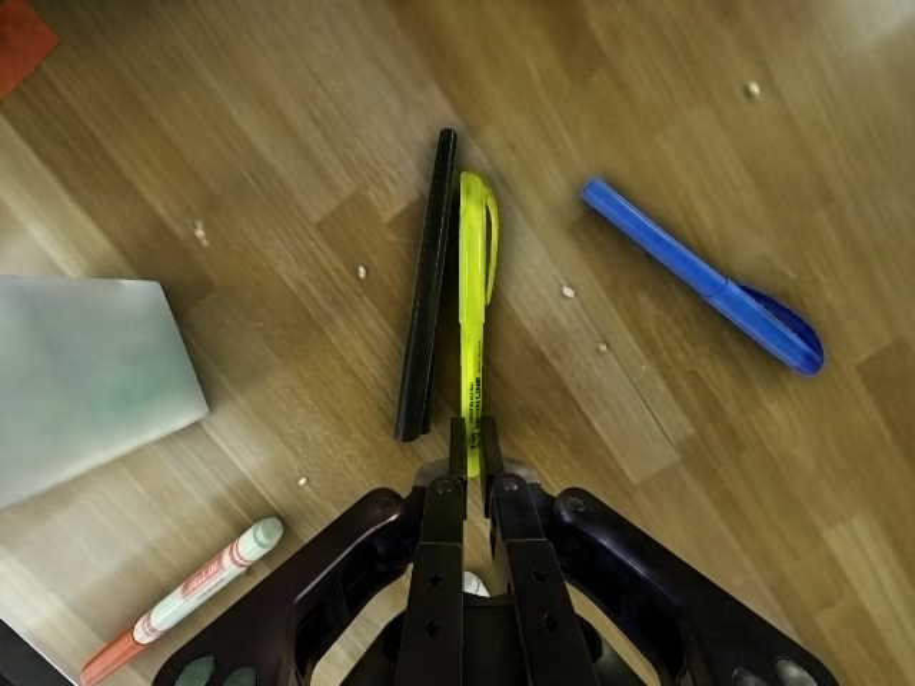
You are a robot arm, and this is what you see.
Prompt: Is the gripper lined up with the black pen @ x=429, y=269 to within 3.3 centimetres?
Response: No

Prompt: to get to the blue pen @ x=678, y=259, which way does the gripper go and how far on each axis
Response: Move 8.9 centimetres right, 8.0 centimetres up and 1.5 centimetres forward.

Prompt: Measured only along the gripper's pointing direction, how far away from the fingertips is the black pen @ x=429, y=269?
Response: Approximately 1.3 centimetres.

